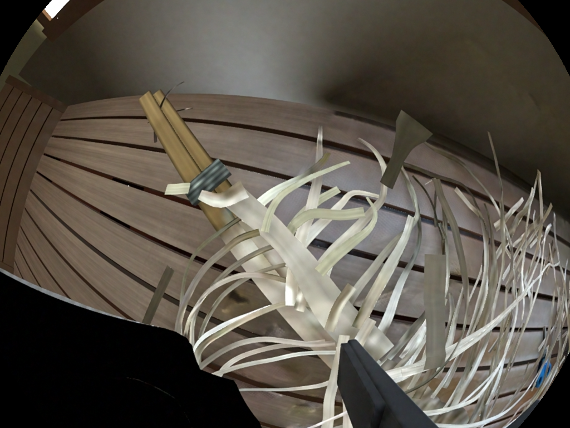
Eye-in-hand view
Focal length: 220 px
| the spot at pixel x=467, y=371 z distance from camera | 131 mm |
| camera depth of the spot at pixel x=149, y=344 | 13 mm |
| 3D dist the cream straw-like strips at x=249, y=219 to the spot at pixel x=380, y=274 | 108 mm |
| depth to the cream straw-like strips at x=249, y=219 | 161 mm |
| distance from camera to the spot at pixel x=246, y=265 | 166 mm |
